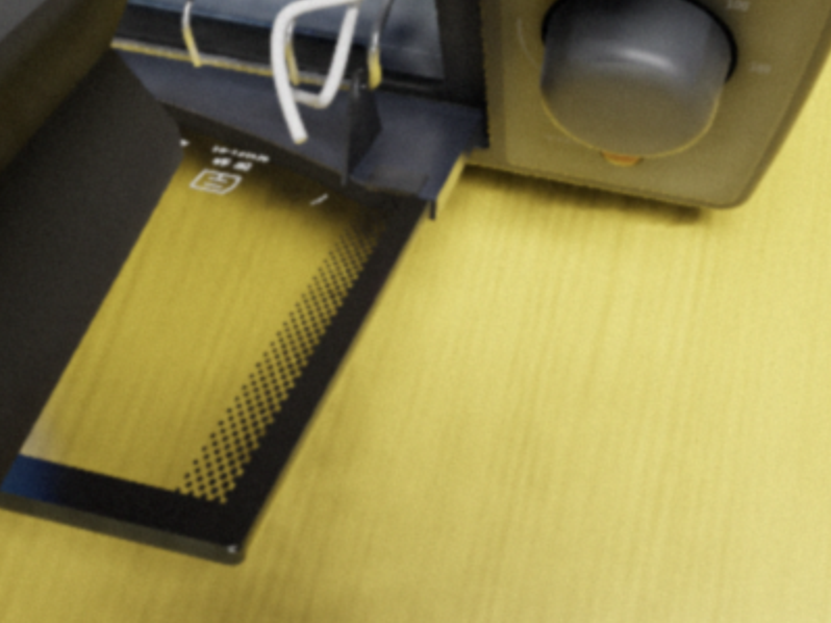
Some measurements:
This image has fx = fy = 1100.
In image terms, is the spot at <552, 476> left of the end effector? no
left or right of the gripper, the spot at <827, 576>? right
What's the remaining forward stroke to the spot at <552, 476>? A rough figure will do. about 10 cm
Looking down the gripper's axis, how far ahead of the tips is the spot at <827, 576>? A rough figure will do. about 8 cm
